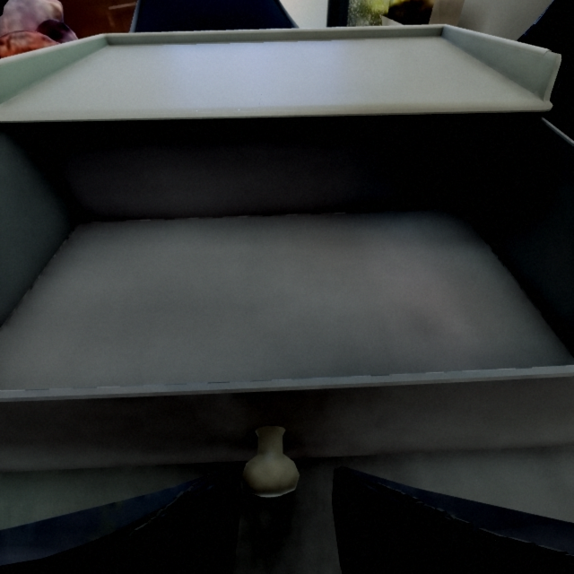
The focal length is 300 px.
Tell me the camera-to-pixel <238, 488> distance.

Around 75 mm.

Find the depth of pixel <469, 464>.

Around 98 mm.

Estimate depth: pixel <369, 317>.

The depth is 132 mm.

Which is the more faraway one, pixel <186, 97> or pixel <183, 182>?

Pixel <183, 182>, it's more distant.

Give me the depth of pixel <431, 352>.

About 120 mm.

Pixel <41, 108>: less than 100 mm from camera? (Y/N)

N

